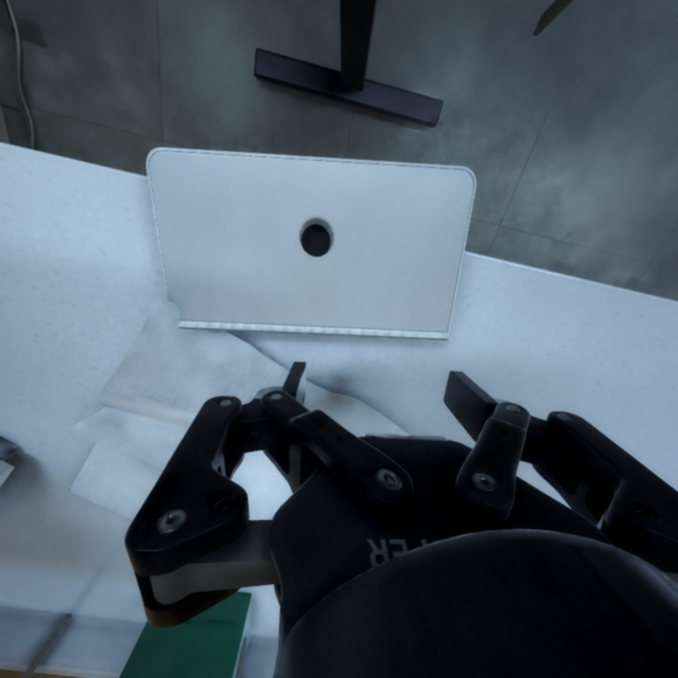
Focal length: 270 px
(1) Based on this photo, what's the distance between the spot at pixel (241, 611) and the grey rectangular panel at (311, 253)? In cm, please.
Solution: about 44.8 cm
(2) How much distance separates the camera from the spot at pixel (241, 611)? In cm, please.
Solution: about 33.8 cm
(3) For my depth test, please say which of the grey rectangular panel at (311, 253) and the spot at pixel (499, 346) is the farther object.
Solution: the spot at pixel (499, 346)
(4) Where along the depth axis is the spot at pixel (508, 190), counting from the camera? In cm, please.
Solution: about 90.6 cm
(5) What's the spatial distance between the spot at pixel (3, 499) and the spot at pixel (499, 346)? In cm, please.
Solution: about 52.0 cm
(6) Which is the closer of the two, the spot at pixel (604, 522) or the spot at pixel (597, 675)?
Solution: the spot at pixel (597, 675)
(7) What's farther from the viewpoint: the spot at pixel (3, 499) or the spot at pixel (246, 218)?
Solution: the spot at pixel (3, 499)
